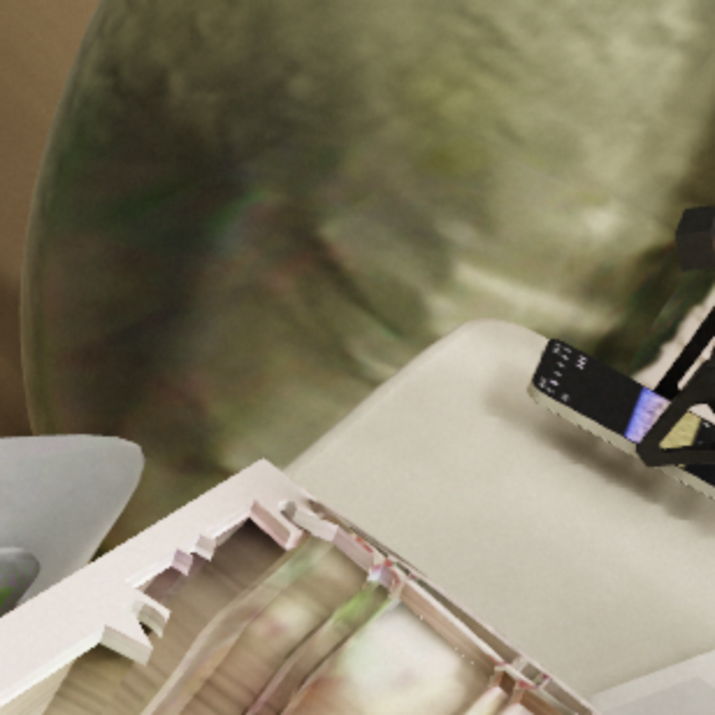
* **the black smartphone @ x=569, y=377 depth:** 4.0 metres
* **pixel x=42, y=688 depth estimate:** 3.1 metres
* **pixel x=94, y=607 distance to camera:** 3.1 metres
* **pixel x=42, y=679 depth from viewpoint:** 3.0 metres
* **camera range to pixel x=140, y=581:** 3.2 metres
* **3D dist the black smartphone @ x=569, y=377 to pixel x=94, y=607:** 0.9 metres
